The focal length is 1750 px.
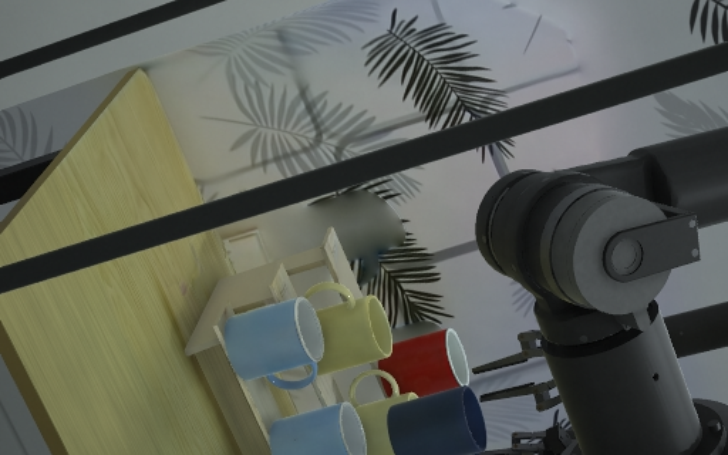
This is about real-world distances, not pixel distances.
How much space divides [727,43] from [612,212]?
154mm

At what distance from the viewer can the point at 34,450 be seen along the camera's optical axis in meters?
3.186

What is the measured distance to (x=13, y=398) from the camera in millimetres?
3166

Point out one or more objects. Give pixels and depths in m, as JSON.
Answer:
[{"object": "wooden tiered shelf", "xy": [259, 285], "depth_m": 2.183}, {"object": "pale yellow mug", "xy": [360, 317], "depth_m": 2.120}, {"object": "light blue mug", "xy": [279, 326], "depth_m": 2.052}]

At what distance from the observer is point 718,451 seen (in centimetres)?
144.6

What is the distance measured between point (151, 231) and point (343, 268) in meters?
0.808

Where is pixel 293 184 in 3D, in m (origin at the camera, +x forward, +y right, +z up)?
(1.381, -0.056, 0.034)

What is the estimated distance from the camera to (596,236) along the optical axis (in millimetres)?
1330

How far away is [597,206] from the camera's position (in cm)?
132.9

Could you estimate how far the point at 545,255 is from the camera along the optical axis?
135.8 cm

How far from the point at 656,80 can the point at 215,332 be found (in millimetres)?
904

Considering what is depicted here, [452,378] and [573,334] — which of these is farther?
[452,378]

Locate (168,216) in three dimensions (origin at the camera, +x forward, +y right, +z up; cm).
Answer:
(141.7, -15.9, 0.9)

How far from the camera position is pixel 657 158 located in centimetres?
149.3

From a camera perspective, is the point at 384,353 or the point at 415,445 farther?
the point at 384,353

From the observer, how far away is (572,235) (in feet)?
4.365

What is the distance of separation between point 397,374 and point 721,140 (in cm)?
78.8

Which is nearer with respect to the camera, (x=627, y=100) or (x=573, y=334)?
(x=627, y=100)
